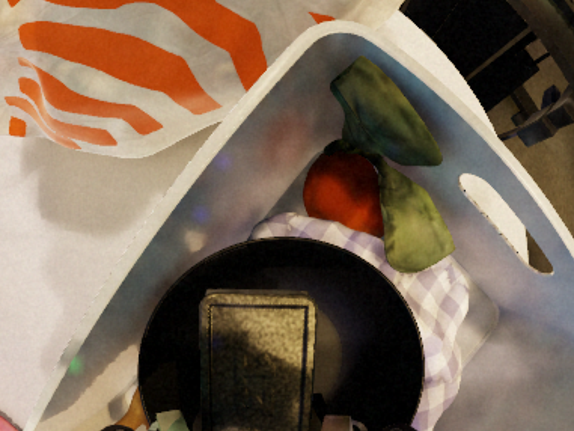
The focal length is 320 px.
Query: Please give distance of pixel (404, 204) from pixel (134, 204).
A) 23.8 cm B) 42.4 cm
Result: A) 23.8 cm
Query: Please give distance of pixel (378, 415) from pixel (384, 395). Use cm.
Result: 1.4 cm
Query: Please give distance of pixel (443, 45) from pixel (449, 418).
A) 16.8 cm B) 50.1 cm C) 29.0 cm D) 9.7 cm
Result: B) 50.1 cm
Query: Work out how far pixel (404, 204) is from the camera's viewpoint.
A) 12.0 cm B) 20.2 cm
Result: B) 20.2 cm
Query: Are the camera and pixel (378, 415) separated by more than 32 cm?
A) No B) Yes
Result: A) No
